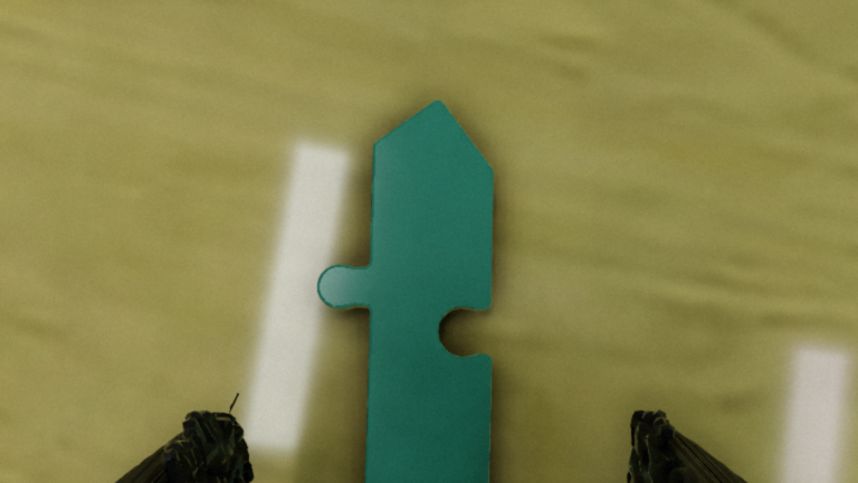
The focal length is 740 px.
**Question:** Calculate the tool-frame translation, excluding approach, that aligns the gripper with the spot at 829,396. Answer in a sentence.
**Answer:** The alignment correction needed for the spot at 829,396 in the tool frame is 7 centimeters right and 2 centimeters down.

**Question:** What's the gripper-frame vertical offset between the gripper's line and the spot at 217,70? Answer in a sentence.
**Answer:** According to the wrist camera, the spot at 217,70 sits relative to the claw's center line at 3 centimeters up.

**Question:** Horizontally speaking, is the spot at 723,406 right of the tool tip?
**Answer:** yes

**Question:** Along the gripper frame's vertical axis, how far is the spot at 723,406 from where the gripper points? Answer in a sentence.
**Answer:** The gripper's vertical error to the spot at 723,406, expressed in its own frame, is 2 centimeters down.

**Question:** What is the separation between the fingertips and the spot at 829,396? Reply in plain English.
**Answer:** Straight-line range from the fingertips to the spot at 829,396: 8 centimeters.

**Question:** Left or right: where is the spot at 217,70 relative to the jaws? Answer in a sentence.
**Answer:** To center on the spot at 217,70, the arm must translate left.

